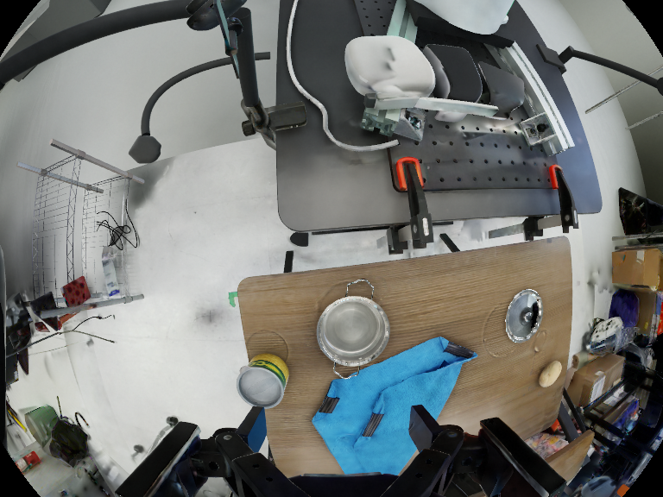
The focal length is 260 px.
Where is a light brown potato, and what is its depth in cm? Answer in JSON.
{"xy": [555, 367], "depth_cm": 34.3}
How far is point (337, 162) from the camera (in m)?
0.31
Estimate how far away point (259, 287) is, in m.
0.37
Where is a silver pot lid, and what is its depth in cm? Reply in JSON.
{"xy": [523, 317], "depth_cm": 36.8}
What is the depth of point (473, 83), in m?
0.25
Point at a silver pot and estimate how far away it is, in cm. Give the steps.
Pixel: (362, 336)
Edge pixels: (326, 356), (377, 304)
Size in pixels = sqrt((377 - 326)**2 + (356 - 304)**2) = 73 px
Real size ~ 9.9 cm
Depth = focal length * real size / size in pixels = 260 * 9.9 / 73 = 35.3 cm
